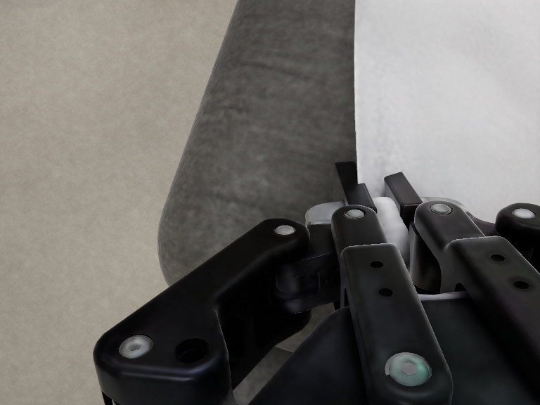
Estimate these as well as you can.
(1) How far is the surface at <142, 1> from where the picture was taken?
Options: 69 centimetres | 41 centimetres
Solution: 69 centimetres
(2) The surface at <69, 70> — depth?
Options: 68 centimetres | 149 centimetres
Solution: 68 centimetres
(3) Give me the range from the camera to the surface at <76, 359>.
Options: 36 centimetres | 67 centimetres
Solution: 67 centimetres
